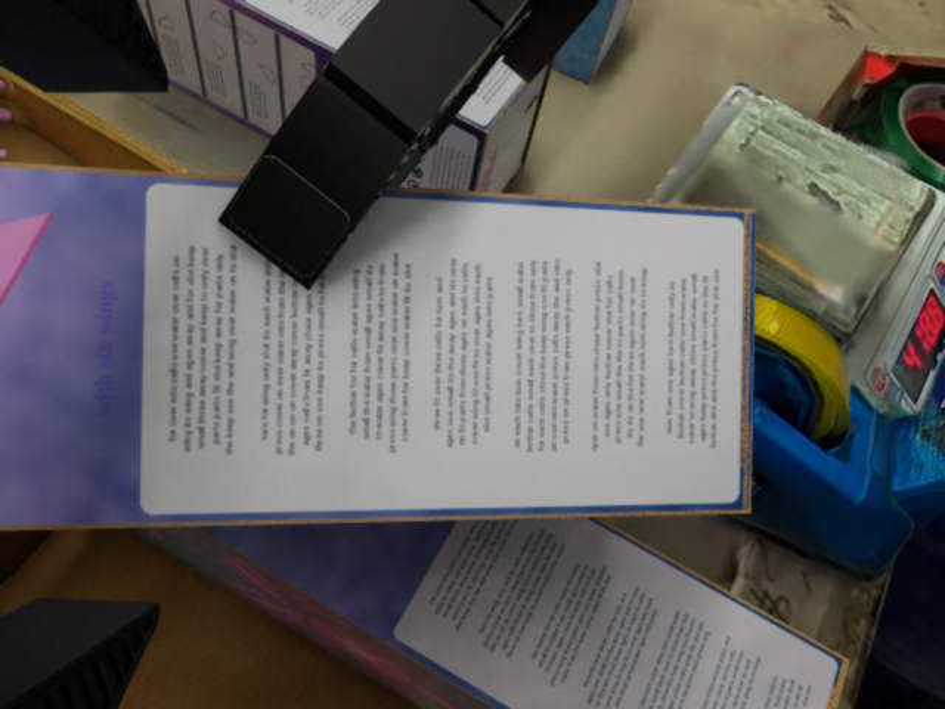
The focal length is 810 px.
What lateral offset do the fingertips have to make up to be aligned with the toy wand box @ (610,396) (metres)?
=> 0.113 m to the right.
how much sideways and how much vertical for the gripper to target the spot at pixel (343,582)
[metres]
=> 0.022 m to the right and 0.087 m down to line up with the spot at pixel (343,582).
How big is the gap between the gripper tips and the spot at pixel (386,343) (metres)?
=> Estimated at 0.056 m.
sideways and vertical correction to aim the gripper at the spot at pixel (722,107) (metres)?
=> The offset is 0.218 m to the right and 0.159 m up.
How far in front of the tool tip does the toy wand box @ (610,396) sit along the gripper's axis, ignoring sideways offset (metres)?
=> Around 0.024 m to go.
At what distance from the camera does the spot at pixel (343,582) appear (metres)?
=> Maybe 0.305 m.
